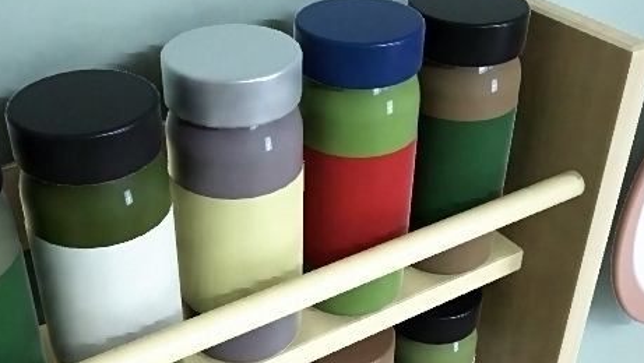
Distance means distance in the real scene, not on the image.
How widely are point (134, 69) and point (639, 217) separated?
316mm

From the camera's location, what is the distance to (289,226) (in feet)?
0.91

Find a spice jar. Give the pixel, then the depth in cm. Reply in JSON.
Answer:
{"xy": [73, 193], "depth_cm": 22.9}

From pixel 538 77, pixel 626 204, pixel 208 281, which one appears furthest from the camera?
pixel 626 204

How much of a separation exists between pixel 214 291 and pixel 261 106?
7.1 centimetres

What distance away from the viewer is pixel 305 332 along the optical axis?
1.032 feet

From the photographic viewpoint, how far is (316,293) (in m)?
0.27

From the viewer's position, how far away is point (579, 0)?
1.334ft

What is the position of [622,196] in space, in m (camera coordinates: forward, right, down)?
(0.515, 0.180, 0.009)

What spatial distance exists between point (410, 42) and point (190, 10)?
0.258 feet

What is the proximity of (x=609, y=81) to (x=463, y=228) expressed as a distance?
72 millimetres

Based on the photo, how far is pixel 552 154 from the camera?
33.0 centimetres

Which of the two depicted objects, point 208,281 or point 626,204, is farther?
point 626,204

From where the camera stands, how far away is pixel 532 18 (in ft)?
1.05

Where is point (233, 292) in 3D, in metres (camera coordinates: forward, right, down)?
(0.279, -0.029, 0.037)

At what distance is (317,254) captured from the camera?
1.010 feet

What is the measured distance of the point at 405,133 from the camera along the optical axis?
28.5 centimetres

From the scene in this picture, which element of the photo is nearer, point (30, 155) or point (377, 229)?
point (30, 155)
